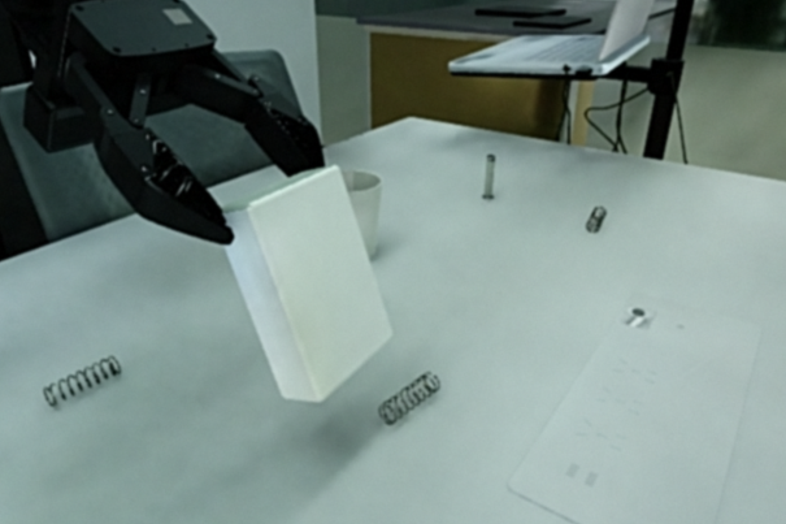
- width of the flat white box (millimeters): 83
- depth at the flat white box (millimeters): 349
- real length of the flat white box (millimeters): 125
